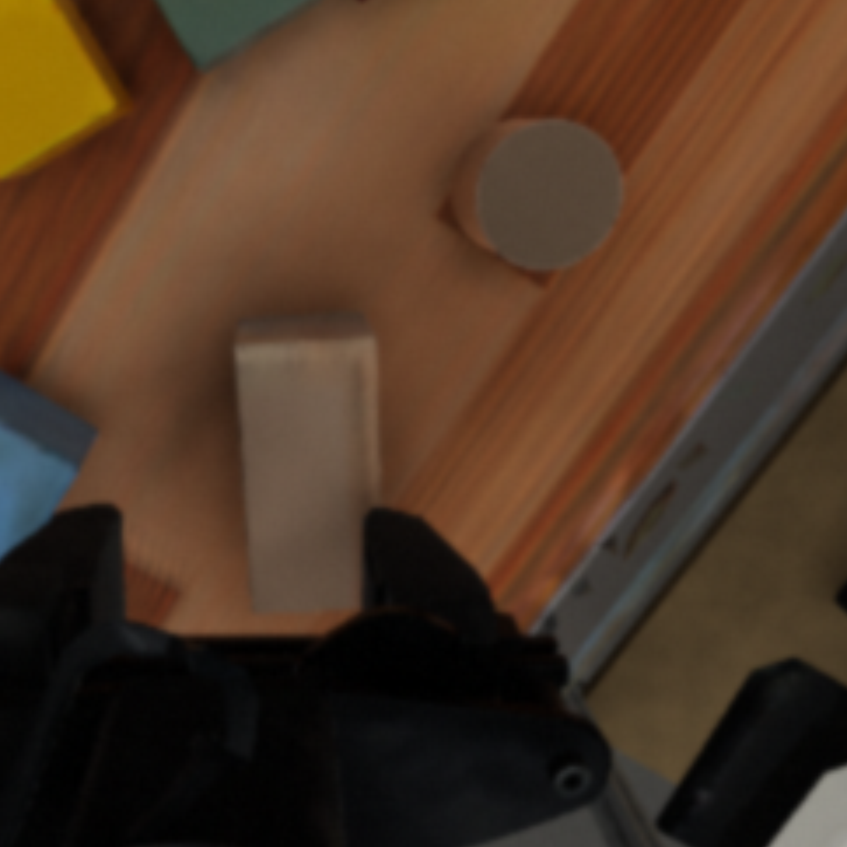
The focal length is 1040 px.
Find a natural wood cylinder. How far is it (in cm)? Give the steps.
Position in the image: (568, 173)
Edges: (452, 194), (622, 194)
Size in the image = 622 − 452 = 170 px
Real size ≈ 3.5 cm
Depth = focal length × real size ÷ size in the image = 1040 × 3.5 ÷ 170 = 21.4 cm
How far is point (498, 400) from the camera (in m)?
0.247
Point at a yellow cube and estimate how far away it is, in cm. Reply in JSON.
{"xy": [43, 85], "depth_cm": 19.8}
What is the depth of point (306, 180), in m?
0.233
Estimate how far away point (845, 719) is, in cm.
30.1
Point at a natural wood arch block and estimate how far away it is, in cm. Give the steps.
Position in the image: (316, 463)
Edges: (303, 315), (319, 608)
Size in the image = √((319 − 303)² + (608 − 315)²) = 293 px
Real size ≈ 6.4 cm
Depth = focal length × real size ÷ size in the image = 1040 × 6.4 ÷ 293 = 22.7 cm
